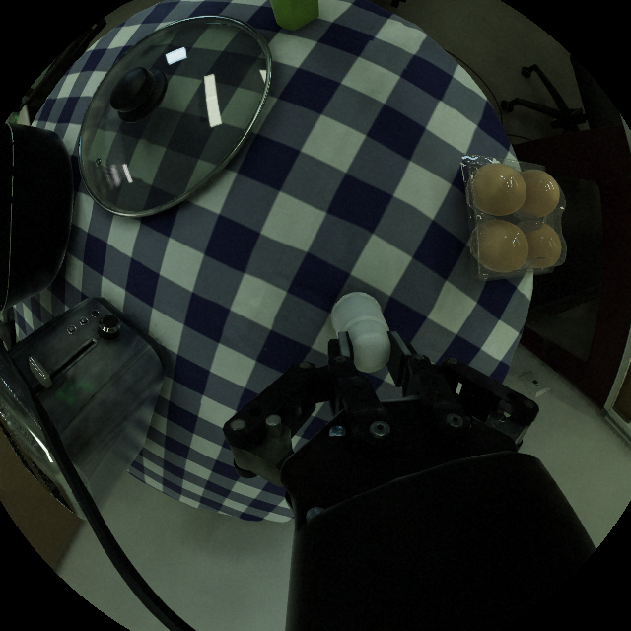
How far from the camera would you say the white bottle located at [363, 325] is?
Answer: Approx. 6.3 in.
Checking: how far is the glass pot lid located at [161, 120] from my camera right now?
Answer: Approx. 5.6 in.
Estimate the extra distance from the camera to the surface at [332, 320] compared with the clear plastic egg box located at [504, 204].
Answer: Approx. 3.1 in.
I'd like to know the distance between the surface at [83, 455] and the white bottle located at [363, 325].
Answer: Approx. 9.2 in.
Which has the larger distance to the camera, the surface at [431, 455] or the desk chair located at [507, 105]?
Answer: The desk chair located at [507, 105].
Does the surface at [83, 455] or the surface at [425, 98] sit farther from the camera?
Answer: The surface at [425, 98].
How much distance separates the camera from the surface at [441, 306]?
Answer: Approx. 8.9 in.
Estimate how far the surface at [431, 455] lies from the surface at [254, 154] in the physical scene.
Answer: Approx. 9.3 in.
